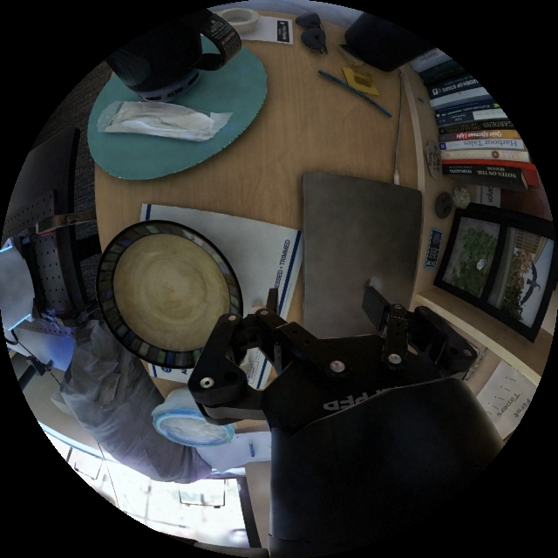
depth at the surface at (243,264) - 262 millimeters.
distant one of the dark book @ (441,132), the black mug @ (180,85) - The dark book.
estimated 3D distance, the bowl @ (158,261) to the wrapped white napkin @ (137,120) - 204 millimeters.
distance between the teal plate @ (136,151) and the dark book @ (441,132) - 568 millimeters.
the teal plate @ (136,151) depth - 169 millimeters.
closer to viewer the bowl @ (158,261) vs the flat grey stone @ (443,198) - The bowl.
